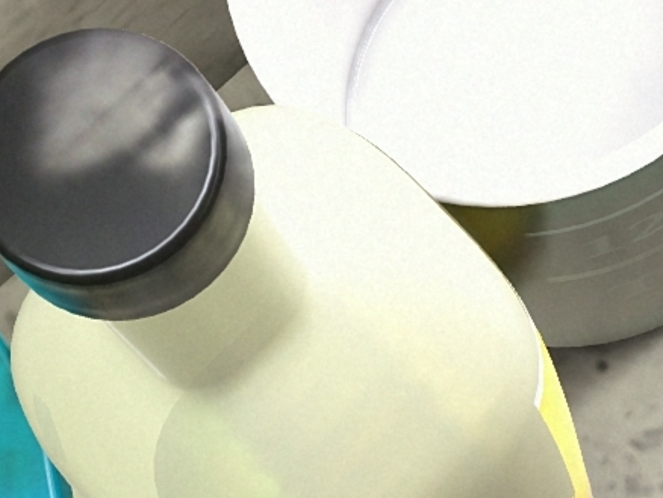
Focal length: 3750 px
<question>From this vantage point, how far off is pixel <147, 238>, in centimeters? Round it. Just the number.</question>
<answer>40</answer>
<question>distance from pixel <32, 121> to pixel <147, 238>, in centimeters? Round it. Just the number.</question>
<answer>2</answer>
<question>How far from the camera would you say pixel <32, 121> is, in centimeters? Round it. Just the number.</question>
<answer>41</answer>
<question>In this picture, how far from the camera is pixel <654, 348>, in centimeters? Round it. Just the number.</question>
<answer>66</answer>
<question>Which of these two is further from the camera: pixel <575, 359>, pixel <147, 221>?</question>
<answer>pixel <575, 359></answer>
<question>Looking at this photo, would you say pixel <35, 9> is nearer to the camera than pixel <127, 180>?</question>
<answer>no</answer>
